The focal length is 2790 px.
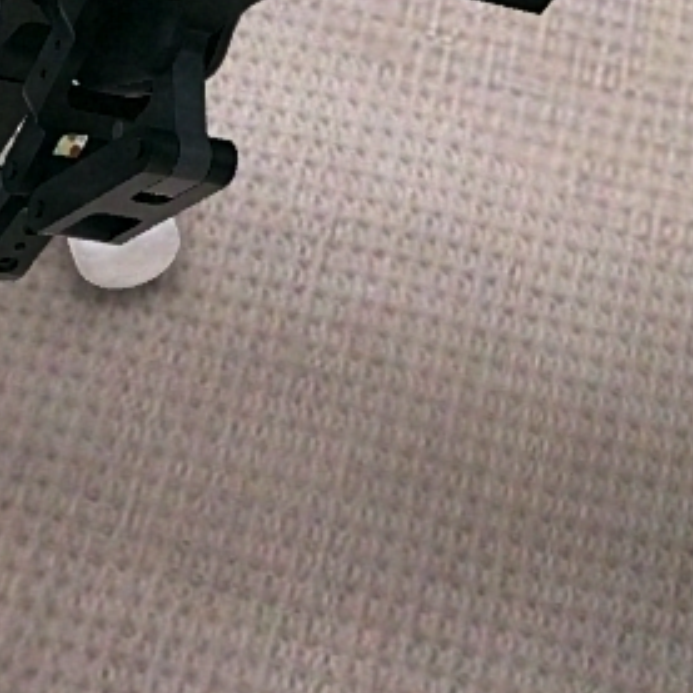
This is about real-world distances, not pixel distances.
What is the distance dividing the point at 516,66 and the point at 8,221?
1.157 feet

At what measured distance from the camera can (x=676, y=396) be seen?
93.9 centimetres

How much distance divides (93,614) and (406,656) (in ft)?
0.320

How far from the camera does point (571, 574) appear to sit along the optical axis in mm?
890

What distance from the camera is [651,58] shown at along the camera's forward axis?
40.82 inches

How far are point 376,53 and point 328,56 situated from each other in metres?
0.018

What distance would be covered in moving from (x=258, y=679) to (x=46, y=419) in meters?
0.118

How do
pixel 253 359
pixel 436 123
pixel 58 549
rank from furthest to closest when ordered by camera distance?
pixel 436 123 > pixel 253 359 > pixel 58 549

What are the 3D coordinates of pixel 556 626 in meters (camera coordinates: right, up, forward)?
(0.066, -0.088, 0.876)

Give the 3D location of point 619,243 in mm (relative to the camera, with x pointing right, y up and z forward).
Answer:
(95, 36, 977)

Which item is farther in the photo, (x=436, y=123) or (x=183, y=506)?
(x=436, y=123)

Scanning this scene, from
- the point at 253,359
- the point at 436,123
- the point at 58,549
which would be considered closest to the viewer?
the point at 58,549

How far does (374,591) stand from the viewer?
0.877 metres

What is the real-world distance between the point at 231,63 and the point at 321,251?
0.095m

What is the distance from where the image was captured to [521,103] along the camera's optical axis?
3.332 feet

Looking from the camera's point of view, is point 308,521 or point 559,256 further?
point 559,256

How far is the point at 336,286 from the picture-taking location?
95.3 centimetres

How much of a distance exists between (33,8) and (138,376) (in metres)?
0.226

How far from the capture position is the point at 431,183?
98.6 centimetres

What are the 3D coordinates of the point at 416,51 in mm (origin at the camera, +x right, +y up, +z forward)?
(26, 109, 1028)

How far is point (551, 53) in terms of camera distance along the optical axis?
1.034 metres

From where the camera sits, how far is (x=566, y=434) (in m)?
0.925
